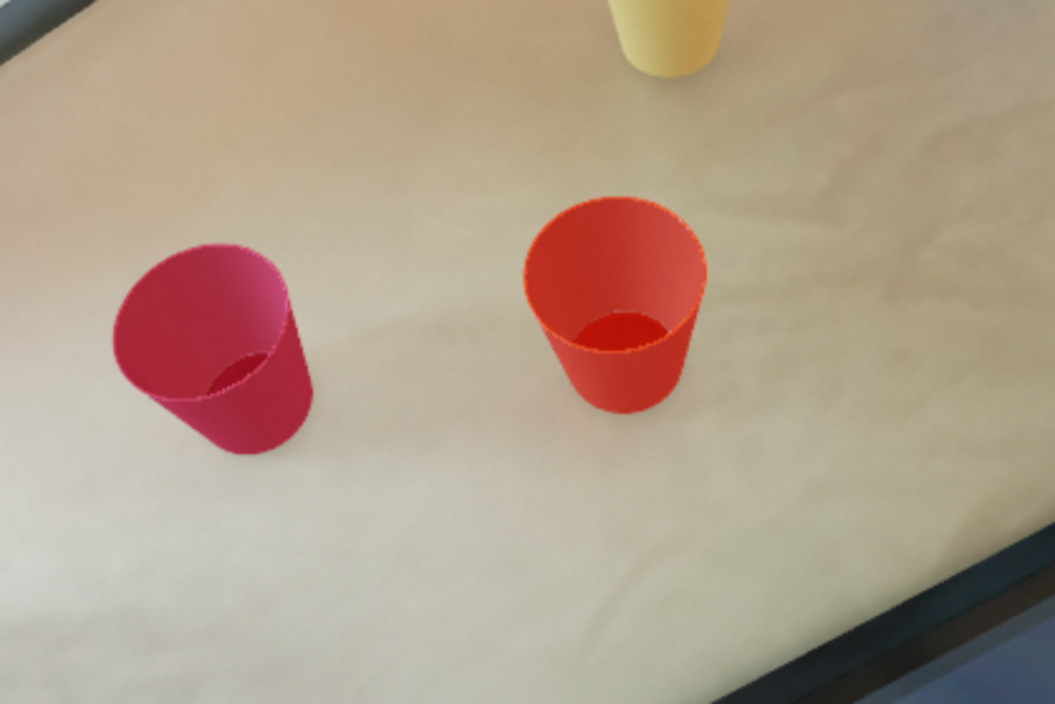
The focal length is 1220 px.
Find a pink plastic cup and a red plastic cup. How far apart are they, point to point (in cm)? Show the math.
Pink plastic cup: at (223, 341), depth ≈ 60.8 cm
Red plastic cup: at (599, 299), depth ≈ 60.2 cm
Gap in the image plane ≈ 18.8 cm
Depth gap = 60.8 - 60.2 = 0.6 cm
Straight-line distance = √(gap in the image plane² + depth gap²) = √(18.8² + 0.6²) = 18.8 cm
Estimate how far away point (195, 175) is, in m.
0.694
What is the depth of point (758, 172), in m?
0.651
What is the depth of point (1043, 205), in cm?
62.0
